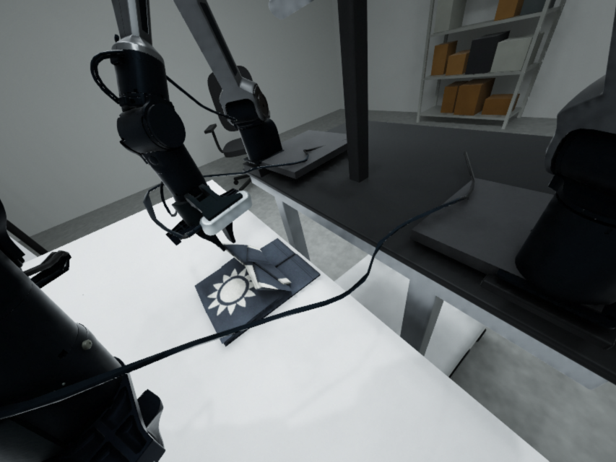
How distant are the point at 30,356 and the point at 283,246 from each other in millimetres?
430

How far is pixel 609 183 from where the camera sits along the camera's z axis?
158mm

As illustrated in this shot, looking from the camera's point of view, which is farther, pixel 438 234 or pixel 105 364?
pixel 438 234

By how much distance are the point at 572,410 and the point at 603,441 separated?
79 millimetres

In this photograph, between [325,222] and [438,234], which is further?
[325,222]

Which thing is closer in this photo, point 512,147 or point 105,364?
point 105,364

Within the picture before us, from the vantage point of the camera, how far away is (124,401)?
14.7 cm

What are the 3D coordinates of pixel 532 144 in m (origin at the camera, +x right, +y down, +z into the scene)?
(0.456, -0.180, 0.471)

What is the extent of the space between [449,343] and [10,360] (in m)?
0.96

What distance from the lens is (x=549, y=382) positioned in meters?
0.84

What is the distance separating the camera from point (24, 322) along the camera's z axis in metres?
0.10

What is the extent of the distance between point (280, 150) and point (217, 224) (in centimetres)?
37.4

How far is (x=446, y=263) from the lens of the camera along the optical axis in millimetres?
284

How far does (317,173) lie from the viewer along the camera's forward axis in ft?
1.79

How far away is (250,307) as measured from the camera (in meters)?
0.40

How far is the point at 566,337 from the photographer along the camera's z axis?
8.04 inches

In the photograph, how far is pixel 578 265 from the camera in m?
0.18

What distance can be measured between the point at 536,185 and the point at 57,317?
1.893 feet

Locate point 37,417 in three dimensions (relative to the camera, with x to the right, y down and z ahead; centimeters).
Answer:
(-14.3, 9.8, 11.1)

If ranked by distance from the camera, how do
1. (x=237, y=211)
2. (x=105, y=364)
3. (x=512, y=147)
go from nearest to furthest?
1. (x=105, y=364)
2. (x=237, y=211)
3. (x=512, y=147)

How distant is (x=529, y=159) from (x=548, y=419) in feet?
3.02

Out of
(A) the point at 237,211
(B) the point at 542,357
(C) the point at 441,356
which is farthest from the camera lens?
(C) the point at 441,356

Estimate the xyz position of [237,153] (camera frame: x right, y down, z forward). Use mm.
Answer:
(-708, -774, 2164)
